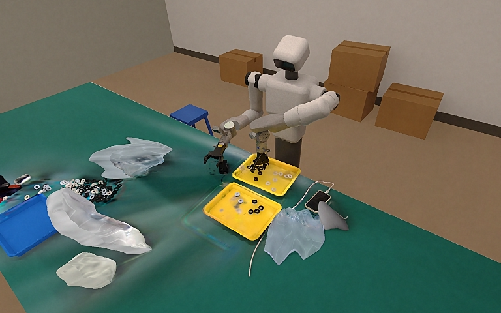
the yellow tray at (248, 178) distance from lens ... 1.63 m
the translucent bag at (134, 158) distance from lens ... 1.66 m
the translucent plastic bag at (301, 237) distance from lens ... 1.29 m
the translucent plastic bag at (301, 237) real width ... 0.28 m
